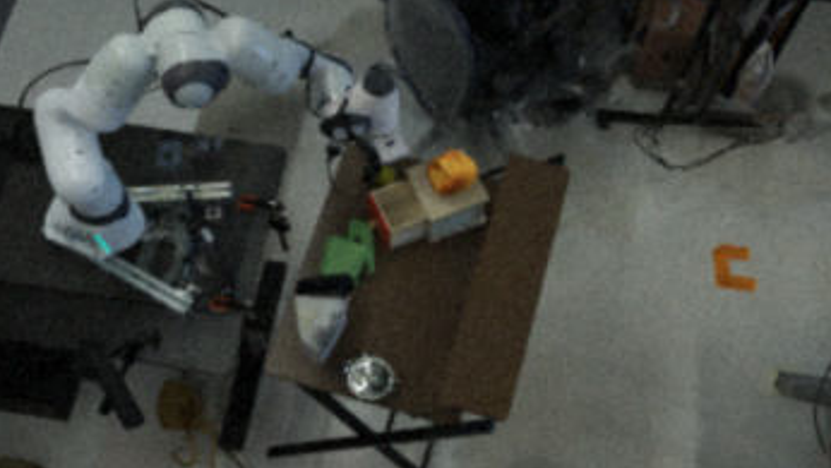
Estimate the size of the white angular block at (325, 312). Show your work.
Real span: about 18.5 cm
Edge pixels: (325, 276), (325, 360)
Apparent span = 360 - 276 = 84 px
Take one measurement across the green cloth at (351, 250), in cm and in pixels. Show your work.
Real span: about 11.8 cm
Edge pixels: (324, 245), (374, 255)
Apparent span = sqrt((374 - 324)^2 + (255 - 245)^2) = 51 px
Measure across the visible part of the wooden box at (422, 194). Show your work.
Real span: about 18.3 cm
Edge pixels: (413, 167), (439, 239)
Apparent span = sqrt((439 - 413)^2 + (239 - 167)^2) = 77 px
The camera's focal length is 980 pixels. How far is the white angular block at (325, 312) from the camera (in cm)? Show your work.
Distance from the camera = focal length * real span / apparent span = 980 * 18.5 / 84 = 215.8 cm
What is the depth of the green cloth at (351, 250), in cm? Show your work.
Distance from the camera = focal length * real span / apparent span = 980 * 11.8 / 51 = 226.7 cm
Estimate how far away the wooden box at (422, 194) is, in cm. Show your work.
Distance from the camera = focal length * real span / apparent span = 980 * 18.3 / 77 = 232.9 cm
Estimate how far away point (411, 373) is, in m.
2.187
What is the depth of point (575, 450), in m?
2.848
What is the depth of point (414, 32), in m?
2.672
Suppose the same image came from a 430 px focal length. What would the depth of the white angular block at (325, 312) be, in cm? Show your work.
Distance from the camera = focal length * real span / apparent span = 430 * 18.5 / 84 = 94.7 cm
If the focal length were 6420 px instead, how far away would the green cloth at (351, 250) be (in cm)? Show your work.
Distance from the camera = focal length * real span / apparent span = 6420 * 11.8 / 51 = 1485.4 cm
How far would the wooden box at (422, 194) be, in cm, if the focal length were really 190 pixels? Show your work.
Distance from the camera = focal length * real span / apparent span = 190 * 18.3 / 77 = 45.2 cm
